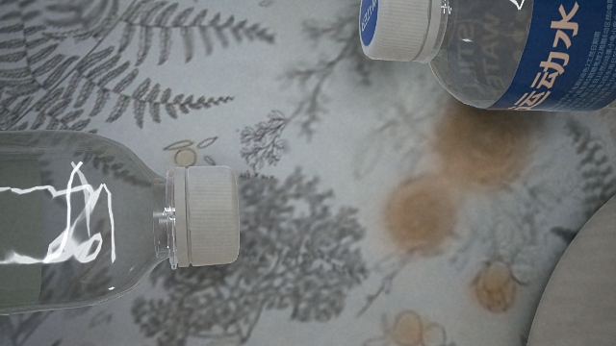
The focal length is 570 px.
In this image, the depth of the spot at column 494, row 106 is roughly 8 in.
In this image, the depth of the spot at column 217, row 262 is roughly 7 in.
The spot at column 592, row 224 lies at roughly 8 in from the camera.
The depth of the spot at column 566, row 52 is 7 in.
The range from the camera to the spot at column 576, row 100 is 8 in.
